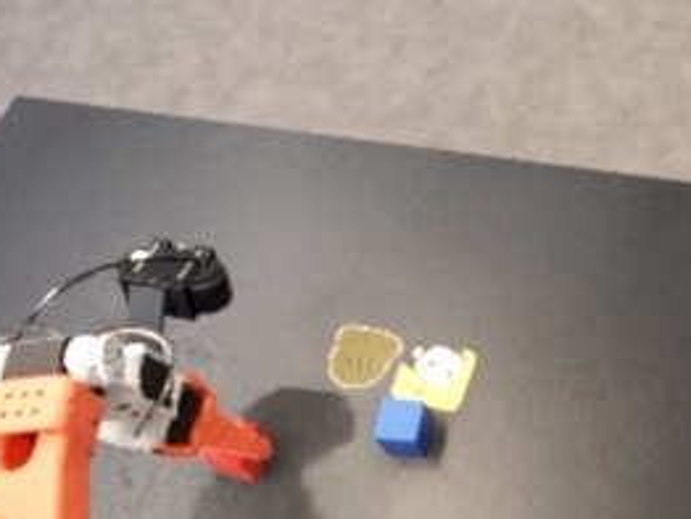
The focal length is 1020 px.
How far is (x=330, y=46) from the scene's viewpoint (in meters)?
2.020

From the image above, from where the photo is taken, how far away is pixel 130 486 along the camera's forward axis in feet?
2.373

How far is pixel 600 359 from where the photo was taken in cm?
65.5

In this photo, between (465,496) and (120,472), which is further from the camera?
(120,472)

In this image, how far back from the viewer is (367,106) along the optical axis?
74.83 inches

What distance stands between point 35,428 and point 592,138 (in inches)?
53.18

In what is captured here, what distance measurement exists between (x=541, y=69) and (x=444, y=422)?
1262 millimetres

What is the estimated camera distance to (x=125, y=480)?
2.385 feet

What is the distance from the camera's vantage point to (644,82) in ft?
5.653

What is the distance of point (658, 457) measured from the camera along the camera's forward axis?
0.604m

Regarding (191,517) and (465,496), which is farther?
(191,517)

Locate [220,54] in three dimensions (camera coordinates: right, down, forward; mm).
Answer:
(-233, -395, 2107)

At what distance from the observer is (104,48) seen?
2.227 metres

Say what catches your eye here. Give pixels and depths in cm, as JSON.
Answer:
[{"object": "blue cube", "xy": [394, 420], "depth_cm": 64.9}]

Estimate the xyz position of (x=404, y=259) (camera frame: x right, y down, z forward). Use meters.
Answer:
(0.044, 0.001, 0.754)

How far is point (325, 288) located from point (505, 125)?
108.0 cm

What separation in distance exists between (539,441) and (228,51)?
159.2 cm

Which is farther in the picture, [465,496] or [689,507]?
[465,496]
